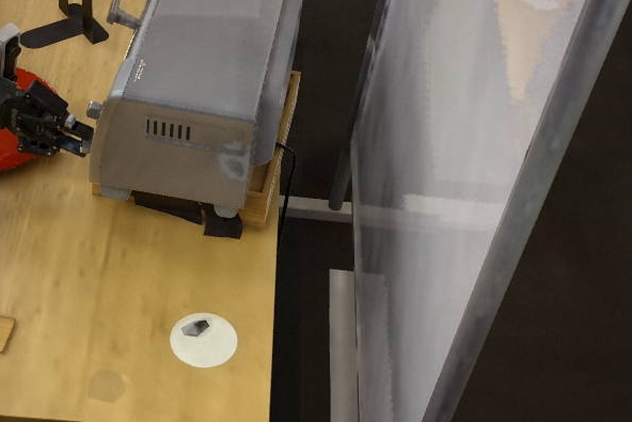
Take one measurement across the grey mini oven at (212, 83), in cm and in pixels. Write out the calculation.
Physical size ≈ 23.0 cm
Opposite edges: (120, 65), (284, 98)
Apparent size = √((284 - 120)² + (98 - 65)²) = 167 px
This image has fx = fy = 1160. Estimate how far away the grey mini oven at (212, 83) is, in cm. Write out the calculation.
Depth = focal length × physical size / apparent size = 1160 × 23.0 / 167 = 159.8 cm
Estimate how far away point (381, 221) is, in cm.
203.2
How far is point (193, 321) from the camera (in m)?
1.587
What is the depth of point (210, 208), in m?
1.712
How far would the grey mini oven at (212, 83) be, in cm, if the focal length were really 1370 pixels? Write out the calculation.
Depth = focal length × physical size / apparent size = 1370 × 23.0 / 167 = 188.7 cm
